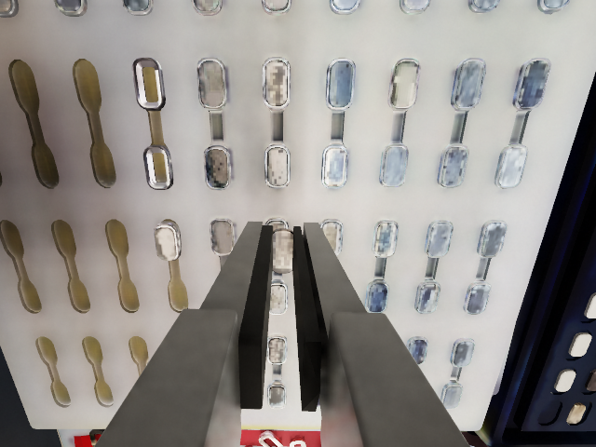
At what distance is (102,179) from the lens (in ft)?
0.323

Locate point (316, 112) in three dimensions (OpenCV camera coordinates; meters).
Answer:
(0.006, -0.037, 0.096)

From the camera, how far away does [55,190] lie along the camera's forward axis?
0.097m

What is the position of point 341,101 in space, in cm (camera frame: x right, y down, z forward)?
(1.4, -4.0, 9.4)

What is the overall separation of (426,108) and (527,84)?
3.1 centimetres

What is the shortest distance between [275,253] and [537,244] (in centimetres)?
10.5

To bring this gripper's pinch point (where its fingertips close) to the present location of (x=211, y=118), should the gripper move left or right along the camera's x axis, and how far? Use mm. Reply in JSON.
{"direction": "left", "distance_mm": 25}

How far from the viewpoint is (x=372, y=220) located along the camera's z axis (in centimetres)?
11.0

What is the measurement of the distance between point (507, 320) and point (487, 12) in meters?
0.116

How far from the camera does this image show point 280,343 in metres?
0.123

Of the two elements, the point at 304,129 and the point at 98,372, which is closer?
the point at 304,129

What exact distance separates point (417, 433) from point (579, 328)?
176 millimetres

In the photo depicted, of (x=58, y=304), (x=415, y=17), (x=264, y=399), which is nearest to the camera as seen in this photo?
(x=415, y=17)

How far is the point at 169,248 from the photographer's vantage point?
0.105m

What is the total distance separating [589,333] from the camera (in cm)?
14.7

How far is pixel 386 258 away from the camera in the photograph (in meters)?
0.116

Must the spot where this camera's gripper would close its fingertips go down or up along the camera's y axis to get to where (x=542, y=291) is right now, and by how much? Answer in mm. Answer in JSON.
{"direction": "down", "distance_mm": 24}

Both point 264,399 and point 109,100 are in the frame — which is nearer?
point 109,100

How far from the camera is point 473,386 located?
0.459ft

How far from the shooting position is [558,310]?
0.143 m

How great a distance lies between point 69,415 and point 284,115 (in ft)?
0.564

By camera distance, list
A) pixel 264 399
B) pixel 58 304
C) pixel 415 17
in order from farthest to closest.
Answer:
1. pixel 264 399
2. pixel 58 304
3. pixel 415 17

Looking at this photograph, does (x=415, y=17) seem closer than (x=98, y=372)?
Yes

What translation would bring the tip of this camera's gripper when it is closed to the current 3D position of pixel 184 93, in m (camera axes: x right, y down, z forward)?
(-0.033, -0.049, 0.010)

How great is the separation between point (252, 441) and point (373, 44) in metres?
0.212

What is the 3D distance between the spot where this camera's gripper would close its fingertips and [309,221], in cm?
3.0

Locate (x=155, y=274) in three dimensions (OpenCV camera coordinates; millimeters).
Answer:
(-58, 20, 111)
